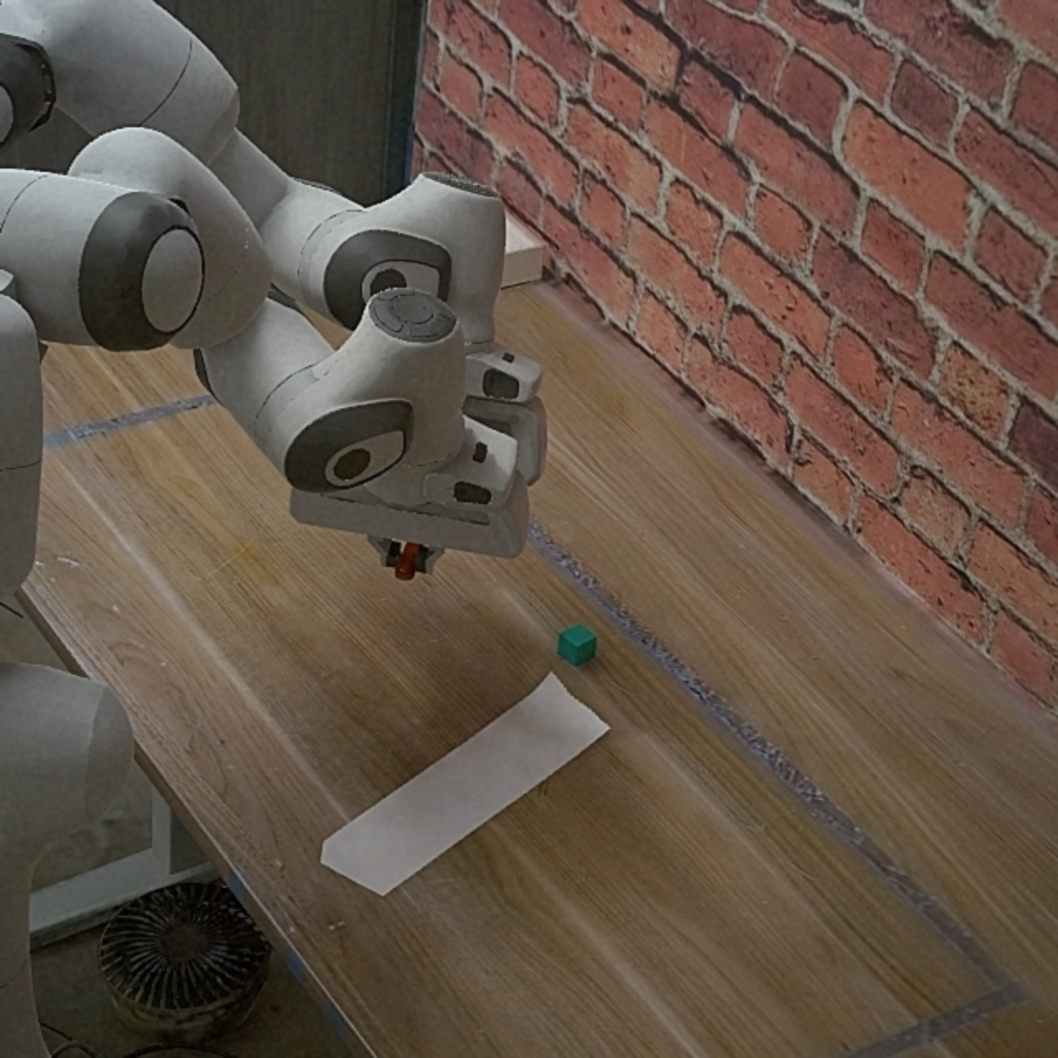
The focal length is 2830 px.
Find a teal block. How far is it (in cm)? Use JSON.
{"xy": [584, 643], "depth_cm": 254.6}
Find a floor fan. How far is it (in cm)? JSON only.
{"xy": [156, 976], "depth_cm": 333.2}
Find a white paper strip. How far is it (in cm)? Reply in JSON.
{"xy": [539, 729], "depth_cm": 247.7}
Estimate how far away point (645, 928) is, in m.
2.291
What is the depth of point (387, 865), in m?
2.324
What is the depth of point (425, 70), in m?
3.270
